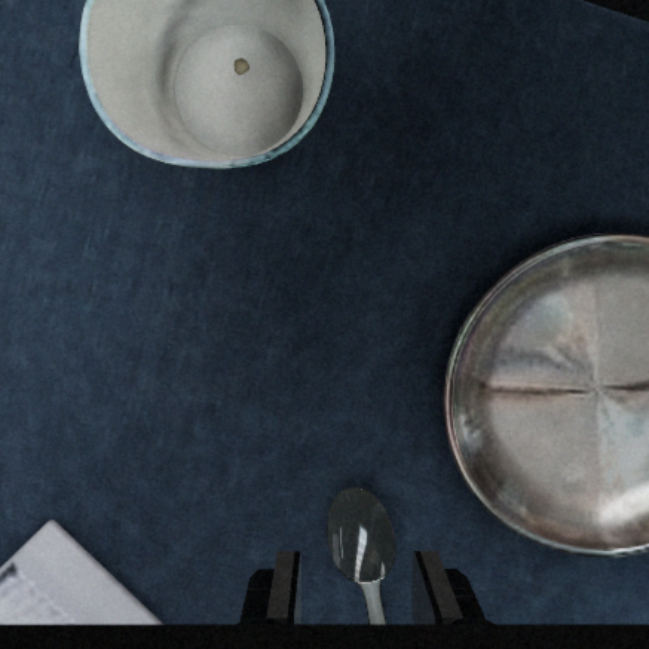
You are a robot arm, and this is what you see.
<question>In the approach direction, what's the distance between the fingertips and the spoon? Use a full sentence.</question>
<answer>Only counting the approach direction, the spoon is forward of the fingertip plane by 0.114 m.</answer>
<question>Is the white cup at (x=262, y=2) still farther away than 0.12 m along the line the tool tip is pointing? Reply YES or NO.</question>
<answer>NO</answer>
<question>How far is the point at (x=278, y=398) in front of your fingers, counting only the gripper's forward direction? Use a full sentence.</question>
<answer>Along the gripper's pointing direction, the point at (x=278, y=398) lies ahead of the fingertips by 0.115 m.</answer>
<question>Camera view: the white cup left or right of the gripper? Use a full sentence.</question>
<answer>In this image, the white cup sits on the gripper's left.</answer>
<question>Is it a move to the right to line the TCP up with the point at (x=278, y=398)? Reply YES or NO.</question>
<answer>NO</answer>
